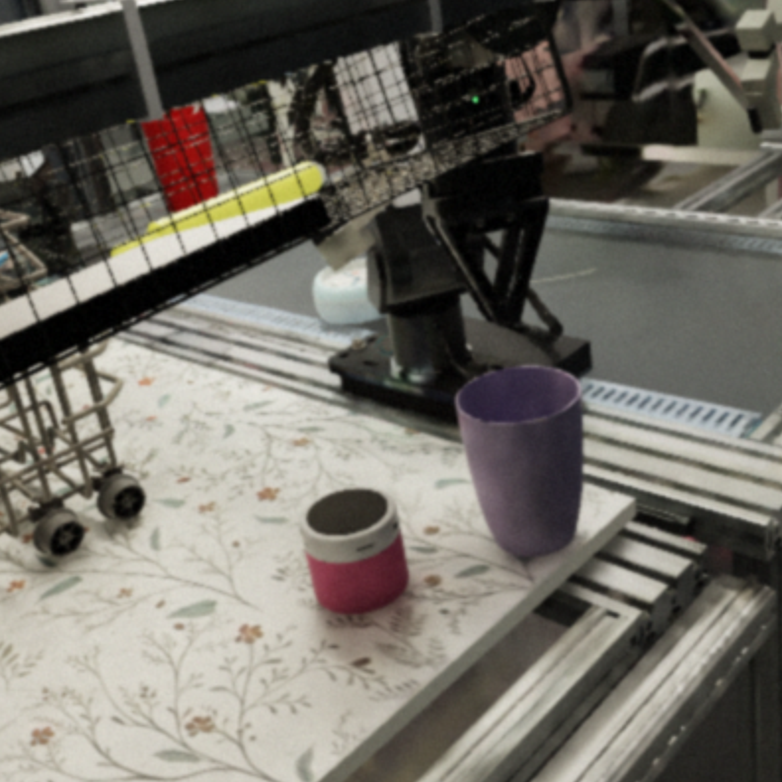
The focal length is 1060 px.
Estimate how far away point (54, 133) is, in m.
0.280
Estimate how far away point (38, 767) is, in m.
0.568
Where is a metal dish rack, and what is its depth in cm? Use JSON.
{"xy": [62, 534], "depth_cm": 74.7}
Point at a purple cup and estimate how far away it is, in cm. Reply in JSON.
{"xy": [542, 480], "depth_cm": 63.6}
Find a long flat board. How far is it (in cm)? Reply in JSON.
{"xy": [70, 322], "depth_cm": 30.7}
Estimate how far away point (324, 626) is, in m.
0.641
